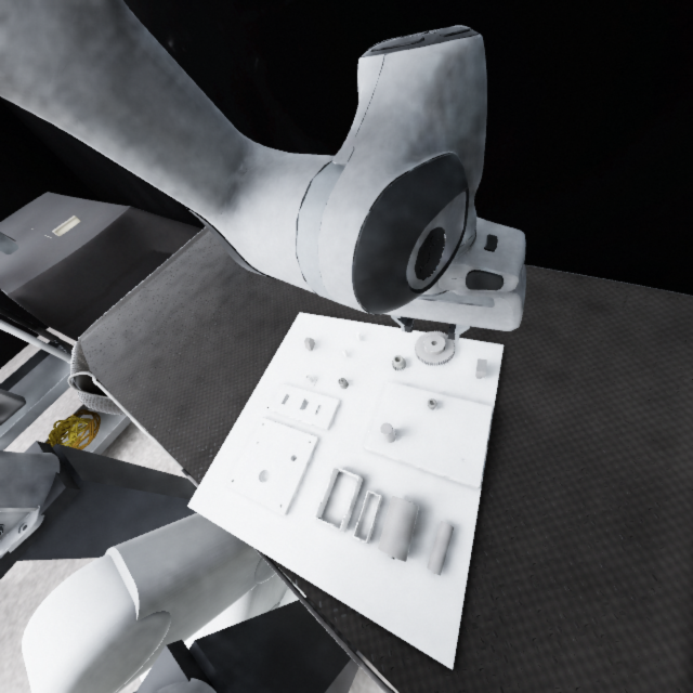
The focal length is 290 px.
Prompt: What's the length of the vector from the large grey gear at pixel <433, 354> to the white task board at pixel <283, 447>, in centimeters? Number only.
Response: 27.4

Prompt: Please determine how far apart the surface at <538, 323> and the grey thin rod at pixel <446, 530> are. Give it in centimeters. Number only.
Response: 33.8

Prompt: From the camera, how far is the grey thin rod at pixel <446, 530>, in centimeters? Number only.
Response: 32.4

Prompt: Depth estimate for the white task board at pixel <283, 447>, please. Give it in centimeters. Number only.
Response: 43.8

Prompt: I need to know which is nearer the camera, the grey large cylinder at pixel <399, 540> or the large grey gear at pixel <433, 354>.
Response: grey large cylinder

